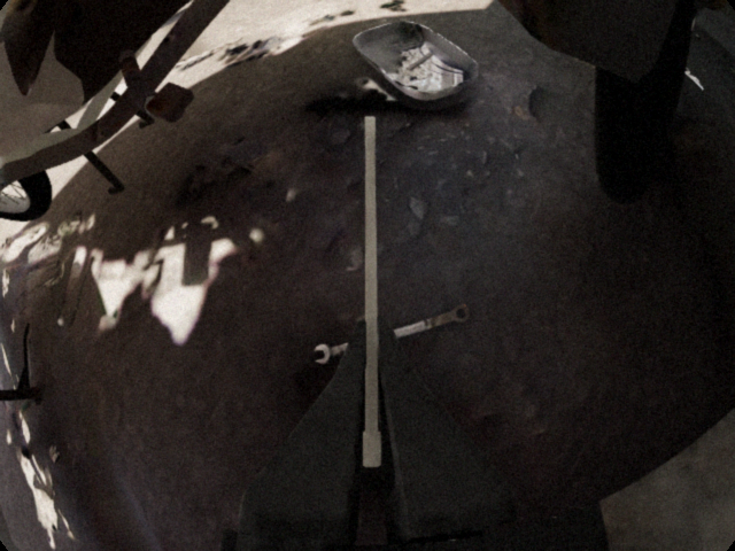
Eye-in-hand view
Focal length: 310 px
Query: Say the depth of the spot at pixel (464, 87). Round it.
Result: about 0.38 meters
Query: Tell me how far into the scene the long off-white bar located at (370, 388) sits, measured from the camera. Round it.
Result: about 0.10 meters
Query: Hey, which is nearer the camera, the spanner located at (439, 319) or the tray located at (397, 45)?
Result: the spanner
Query: The spot at pixel (634, 495) or the spot at pixel (441, 504), farther from camera?
Result: the spot at pixel (634, 495)
Query: Which one is deeper in the image, the spot at pixel (644, 115) or the spot at pixel (548, 6)?
Result: the spot at pixel (644, 115)
Query: Camera-to-spot at pixel (156, 22) range? Round it.
Result: about 0.20 meters
